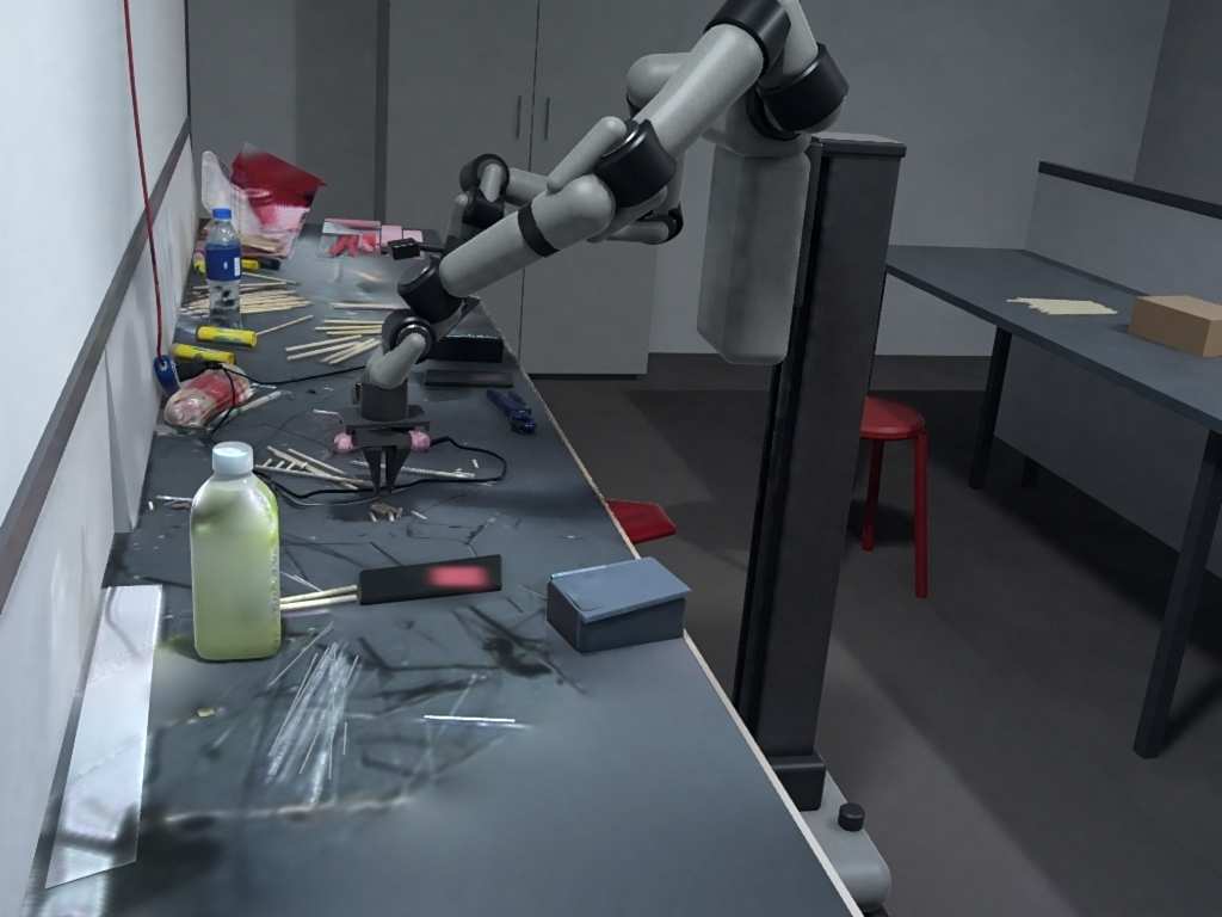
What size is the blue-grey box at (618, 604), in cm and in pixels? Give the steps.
Actual size ~ 15.6 cm
Endpoints: (546, 617), (690, 593)
Size in the image = sqrt((690 - 546)**2 + (617 - 593)**2) = 146 px
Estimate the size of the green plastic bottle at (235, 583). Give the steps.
Actual size ~ 17.8 cm
Endpoints: (232, 475), (238, 658)
Size in the image = sqrt((238 - 232)**2 + (658 - 475)**2) = 183 px
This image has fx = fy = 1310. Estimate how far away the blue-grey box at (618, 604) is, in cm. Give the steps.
Depth = focal length * actual size / size in the image = 1310 * 15.6 / 146 = 140.0 cm
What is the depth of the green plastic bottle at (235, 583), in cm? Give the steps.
Depth = focal length * actual size / size in the image = 1310 * 17.8 / 183 = 127.4 cm
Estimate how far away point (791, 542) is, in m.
1.921
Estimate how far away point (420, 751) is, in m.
1.142
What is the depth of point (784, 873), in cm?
102.1
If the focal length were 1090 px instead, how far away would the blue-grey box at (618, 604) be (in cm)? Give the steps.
Depth = focal length * actual size / size in the image = 1090 * 15.6 / 146 = 116.5 cm
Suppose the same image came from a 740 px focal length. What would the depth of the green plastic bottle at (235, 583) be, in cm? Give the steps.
Depth = focal length * actual size / size in the image = 740 * 17.8 / 183 = 72.0 cm
